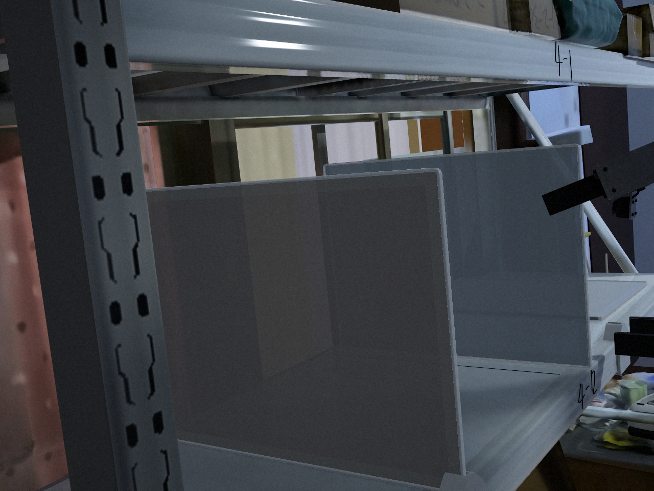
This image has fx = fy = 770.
[request] Which is closest to the camera between pixel (75, 62) and pixel (331, 105)?
A) pixel (331, 105)
B) pixel (75, 62)
[reply] B
[request] Which is closest to the camera between pixel (441, 78) and pixel (210, 85)?
A) pixel (441, 78)
B) pixel (210, 85)
[reply] A
[request] Which is closest to the camera between pixel (389, 484) and pixel (95, 308)?
A) pixel (389, 484)
B) pixel (95, 308)
[reply] B
[request] From the camera, how far is pixel (133, 215)?
A) 368 millimeters
B) 223 millimeters
C) 1009 millimeters
D) 610 millimeters
[reply] A
[request] What is the Euclidean distance between pixel (210, 85) and pixel (133, 215)?
A) 668 millimeters
B) 368 millimeters
[reply] A
[request] How far are pixel (95, 308) and pixel (331, 105) from each other?
A) 908 millimeters
B) 1747 millimeters
C) 3358 millimeters
[reply] A
